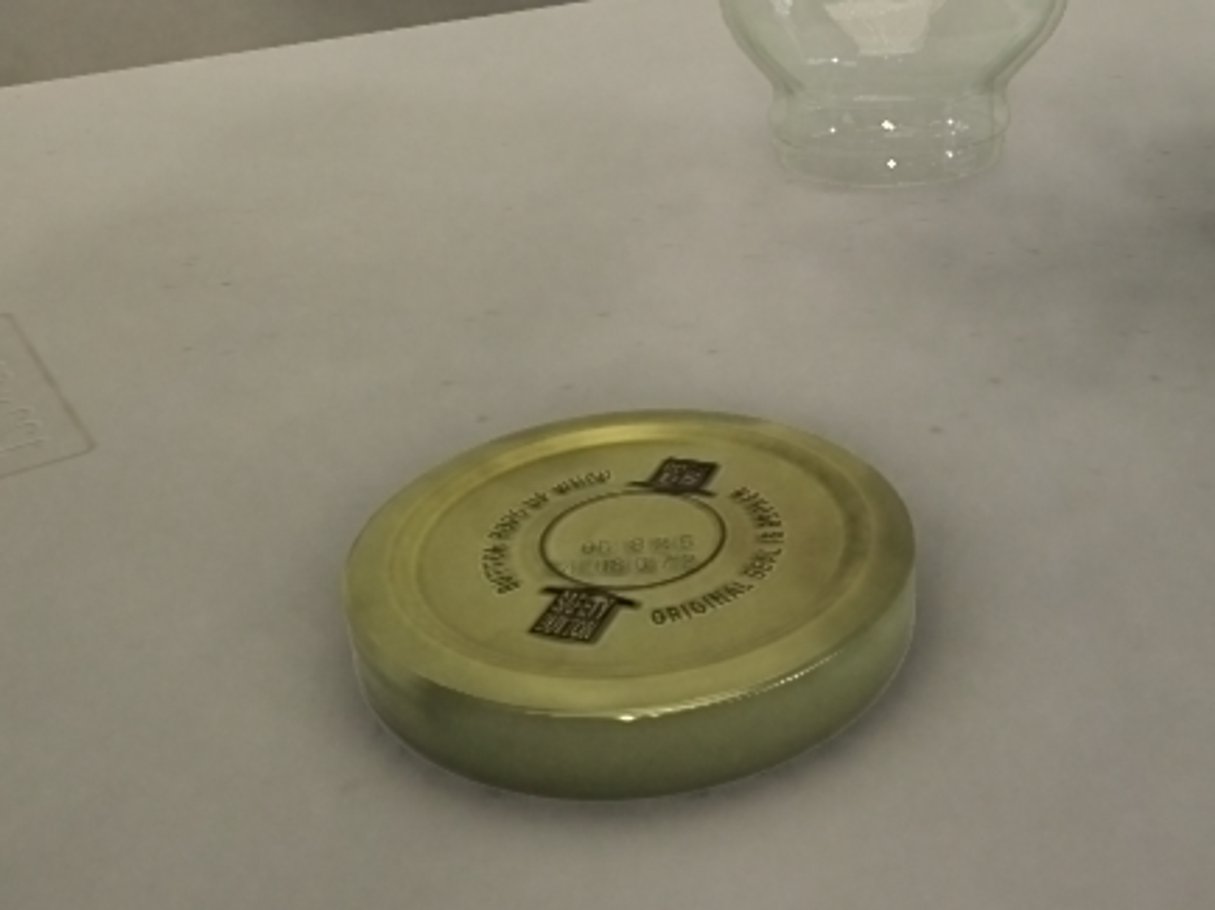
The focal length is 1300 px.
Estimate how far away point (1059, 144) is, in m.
0.34
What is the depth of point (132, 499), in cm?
18.5
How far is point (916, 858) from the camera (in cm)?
11.8
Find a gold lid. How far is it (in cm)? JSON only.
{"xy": [533, 651], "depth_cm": 13.2}
